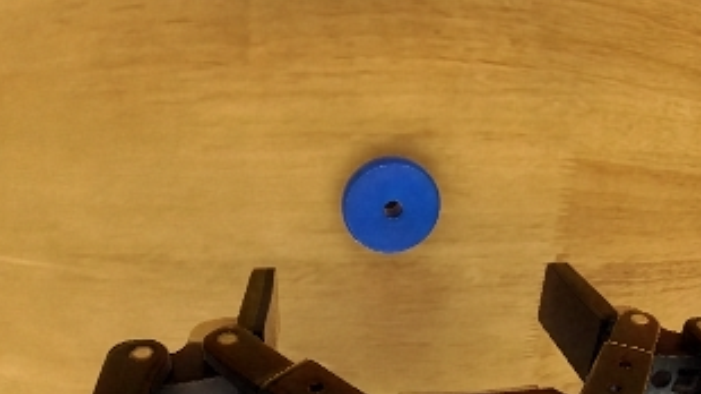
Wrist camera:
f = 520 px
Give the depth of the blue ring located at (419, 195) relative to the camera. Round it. 19 cm
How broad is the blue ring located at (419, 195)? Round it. 4 cm
